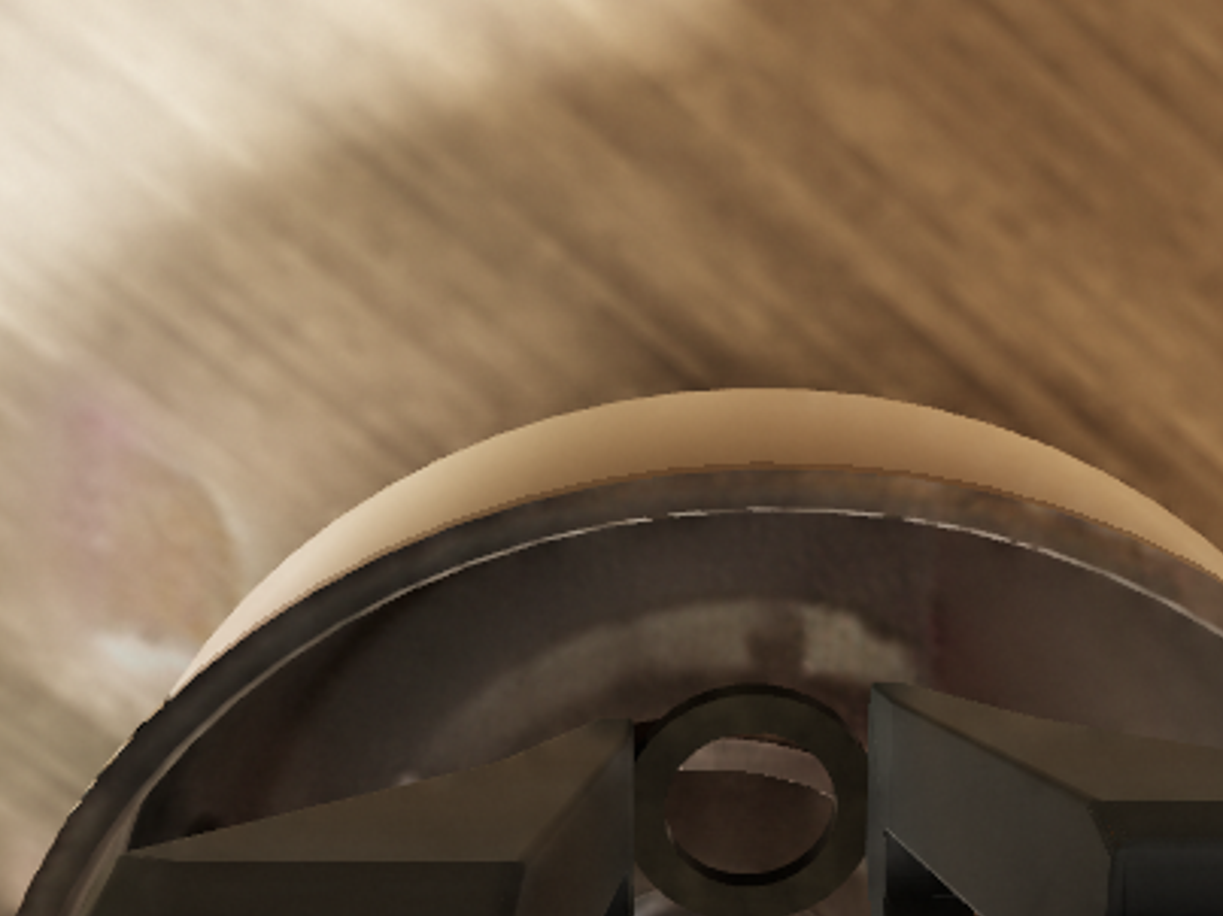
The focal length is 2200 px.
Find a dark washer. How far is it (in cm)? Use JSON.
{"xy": [657, 850], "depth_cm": 17.1}
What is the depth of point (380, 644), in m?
0.205
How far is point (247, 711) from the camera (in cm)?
20.3
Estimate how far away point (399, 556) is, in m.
0.162
